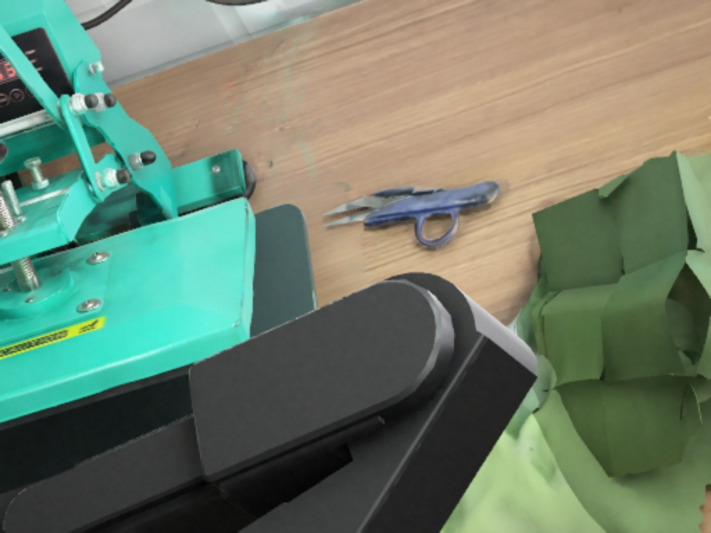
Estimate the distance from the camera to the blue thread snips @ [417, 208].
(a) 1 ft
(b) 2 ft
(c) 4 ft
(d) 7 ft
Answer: (d) 7 ft
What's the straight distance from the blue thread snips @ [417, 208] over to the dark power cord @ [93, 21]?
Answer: 1 ft
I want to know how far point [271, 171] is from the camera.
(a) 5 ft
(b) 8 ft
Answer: (b) 8 ft
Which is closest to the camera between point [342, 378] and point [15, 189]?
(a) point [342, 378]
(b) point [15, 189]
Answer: (a) point [342, 378]
